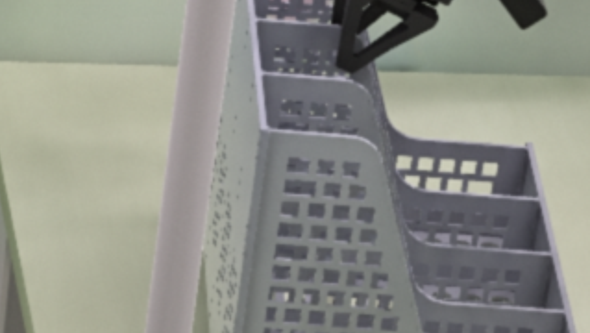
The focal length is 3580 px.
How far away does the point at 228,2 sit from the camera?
5.946 ft

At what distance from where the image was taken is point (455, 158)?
279.7 centimetres

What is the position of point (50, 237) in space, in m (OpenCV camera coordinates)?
(-0.189, 0.055, 2.765)

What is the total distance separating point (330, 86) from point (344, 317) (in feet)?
0.841

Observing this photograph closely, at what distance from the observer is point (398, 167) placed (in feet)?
9.601

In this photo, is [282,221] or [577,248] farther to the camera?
[577,248]

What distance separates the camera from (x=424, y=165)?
9.627 ft

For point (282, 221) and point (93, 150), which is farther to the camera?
point (93, 150)

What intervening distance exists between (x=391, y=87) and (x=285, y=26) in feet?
1.639

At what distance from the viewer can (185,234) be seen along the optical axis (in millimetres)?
1878

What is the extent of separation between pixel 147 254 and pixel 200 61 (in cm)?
94.6

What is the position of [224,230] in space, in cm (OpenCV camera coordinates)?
(-5.1, 4.7, 261.2)

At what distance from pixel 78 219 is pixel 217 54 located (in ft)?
3.220

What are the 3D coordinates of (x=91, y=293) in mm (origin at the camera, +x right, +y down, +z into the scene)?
(-154, 96, 2704)

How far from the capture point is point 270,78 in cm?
248.1

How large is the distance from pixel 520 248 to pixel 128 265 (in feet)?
0.988

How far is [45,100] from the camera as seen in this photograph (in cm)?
294.7

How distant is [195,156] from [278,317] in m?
0.645

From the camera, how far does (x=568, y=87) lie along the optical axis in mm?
3081

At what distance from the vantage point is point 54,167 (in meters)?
2.857
